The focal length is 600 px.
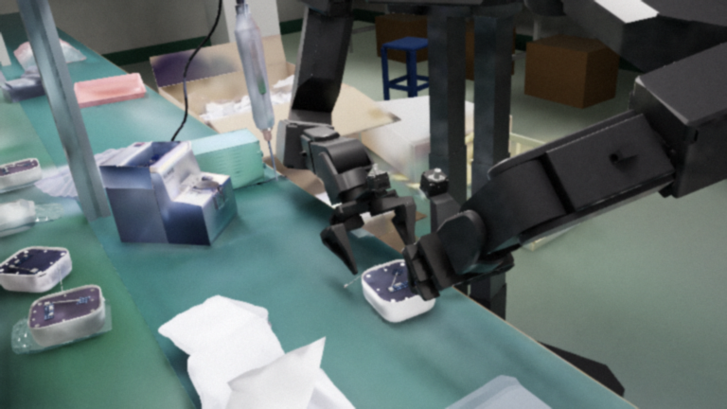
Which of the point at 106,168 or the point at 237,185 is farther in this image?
the point at 237,185

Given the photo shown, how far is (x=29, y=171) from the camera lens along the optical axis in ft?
4.727

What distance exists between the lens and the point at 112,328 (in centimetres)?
91.5

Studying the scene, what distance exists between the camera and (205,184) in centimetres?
113.0

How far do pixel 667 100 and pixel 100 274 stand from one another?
36.66 inches

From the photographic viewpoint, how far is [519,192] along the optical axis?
1.799 feet

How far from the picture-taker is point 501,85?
1074mm

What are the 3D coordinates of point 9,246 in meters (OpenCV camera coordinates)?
(-0.695, 0.083, 1.181)

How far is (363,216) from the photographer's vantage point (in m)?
1.681

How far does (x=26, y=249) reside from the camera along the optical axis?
3.555 feet

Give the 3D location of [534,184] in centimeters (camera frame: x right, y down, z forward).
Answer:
(15.6, -1.9, 54.9)

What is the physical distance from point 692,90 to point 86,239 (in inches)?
42.37

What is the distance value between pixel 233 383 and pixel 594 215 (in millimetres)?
427

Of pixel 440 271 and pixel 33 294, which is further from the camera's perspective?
pixel 33 294

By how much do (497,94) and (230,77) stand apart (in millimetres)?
1544

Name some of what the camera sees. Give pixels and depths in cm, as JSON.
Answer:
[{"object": "white bag", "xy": [217, 326], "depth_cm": 81.6}, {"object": "white housing", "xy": [406, 309], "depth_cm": 85.7}, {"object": "machine", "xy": [204, 204], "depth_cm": 108.1}]

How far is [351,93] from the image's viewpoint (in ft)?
6.756

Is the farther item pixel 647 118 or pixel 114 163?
pixel 114 163
